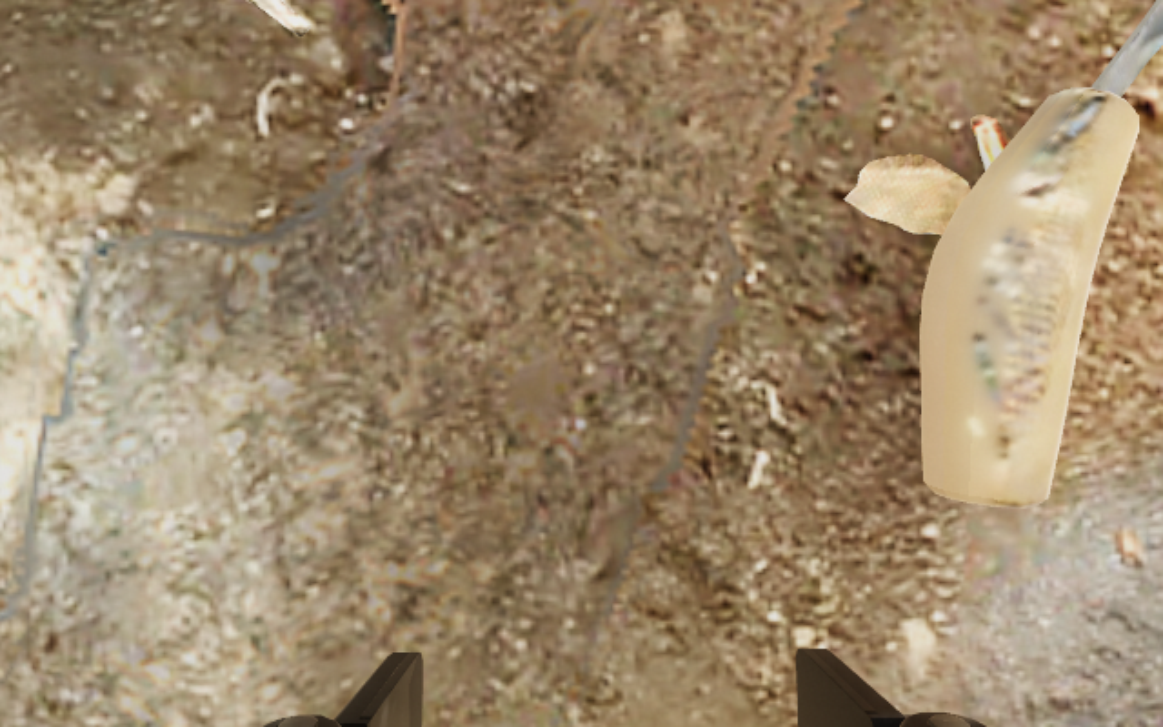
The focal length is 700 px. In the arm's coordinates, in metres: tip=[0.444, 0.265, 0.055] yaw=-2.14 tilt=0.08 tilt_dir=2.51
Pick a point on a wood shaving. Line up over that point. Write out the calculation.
Wood shaving: pixel (914, 202)
Spot straight below the gripper: (598, 554)
Offset right in the picture ≈ 0.113 m
Offset up in the picture ≈ 0.127 m
Picture right, in the arm's axes = (cos(yaw), sin(yaw)) = (cos(-2.14), sin(-2.14)) = (-0.539, -0.842)
Picture up, in the arm's axes = (-sin(yaw), cos(yaw)) = (0.842, -0.539)
Move = offset right × picture right + offset up × picture up = 0.113 × (-0.539, -0.842) + 0.127 × (0.842, -0.539) = (0.046, -0.164) m
Goal = tip + move = (0.444, 0.265) + (0.046, -0.164) = (0.490, 0.101) m
Distance to move = √(0.046² + (-0.164)²) = 0.170 m
Lined up already (within 0.02 m)? 0.170 ≥ 0.02, so no
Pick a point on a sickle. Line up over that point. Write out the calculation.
Sickle: pixel (1071, 162)
Spot straight below the gripper: (598, 554)
Offset right in the picture ≈ 0.143 m
Offset up in the picture ≈ 0.129 m
Picture right, in the arm's axes = (cos(yaw), sin(yaw)) = (cos(-2.14), sin(-2.14)) = (-0.539, -0.842)
Picture up, in the arm's axes = (-sin(yaw), cos(yaw)) = (0.842, -0.539)
Move = offset right × picture right + offset up × picture up = 0.143 × (-0.539, -0.842) + 0.129 × (0.842, -0.539) = (0.032, -0.190) m
Goal = tip + move = (0.444, 0.265) + (0.032, -0.190) = (0.476, 0.075) m
Distance to move = √(0.032² + (-0.190)²) = 0.193 m
Lined up already (within 0.02 m)? 0.193 ≥ 0.02, so no
